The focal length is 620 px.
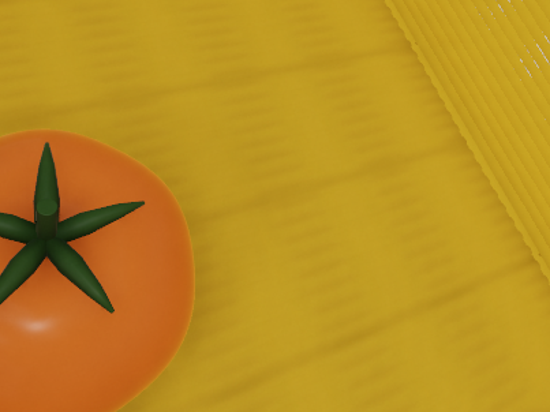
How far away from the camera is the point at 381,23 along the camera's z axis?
0.790ft

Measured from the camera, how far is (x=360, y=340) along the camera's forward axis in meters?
0.184

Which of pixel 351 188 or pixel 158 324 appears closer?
pixel 158 324

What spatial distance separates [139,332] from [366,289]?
0.089m

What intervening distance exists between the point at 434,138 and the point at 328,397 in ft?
0.333

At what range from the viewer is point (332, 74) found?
22.2 centimetres

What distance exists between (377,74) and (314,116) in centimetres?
3.5

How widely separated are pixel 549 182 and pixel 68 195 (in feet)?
0.536

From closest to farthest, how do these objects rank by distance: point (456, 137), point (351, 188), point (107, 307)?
1. point (107, 307)
2. point (351, 188)
3. point (456, 137)

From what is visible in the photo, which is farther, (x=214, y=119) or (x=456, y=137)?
(x=456, y=137)

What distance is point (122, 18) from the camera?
0.204m

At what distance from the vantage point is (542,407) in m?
0.194

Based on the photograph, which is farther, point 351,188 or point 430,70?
point 430,70

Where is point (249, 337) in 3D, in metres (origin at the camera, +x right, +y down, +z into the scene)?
(-0.007, 0.036, 0.174)

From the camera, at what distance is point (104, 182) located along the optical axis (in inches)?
4.88

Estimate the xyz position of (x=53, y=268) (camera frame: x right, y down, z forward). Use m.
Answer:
(-0.040, 0.011, 0.115)

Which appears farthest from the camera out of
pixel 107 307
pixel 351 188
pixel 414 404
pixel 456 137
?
pixel 456 137

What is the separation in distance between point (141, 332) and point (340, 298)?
0.265 ft

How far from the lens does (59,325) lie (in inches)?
4.38

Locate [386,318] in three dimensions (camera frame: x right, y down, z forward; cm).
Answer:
(3.3, 3.3, 19.0)

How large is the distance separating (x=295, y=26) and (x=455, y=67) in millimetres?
62

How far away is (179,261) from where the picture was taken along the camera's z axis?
0.130 metres

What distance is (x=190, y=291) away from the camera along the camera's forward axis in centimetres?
13.4
